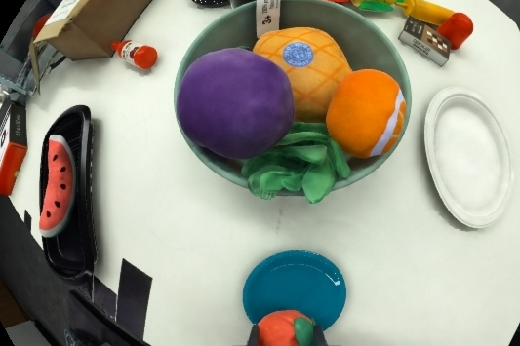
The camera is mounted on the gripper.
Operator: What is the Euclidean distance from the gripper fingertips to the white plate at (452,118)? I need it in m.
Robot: ~0.296 m
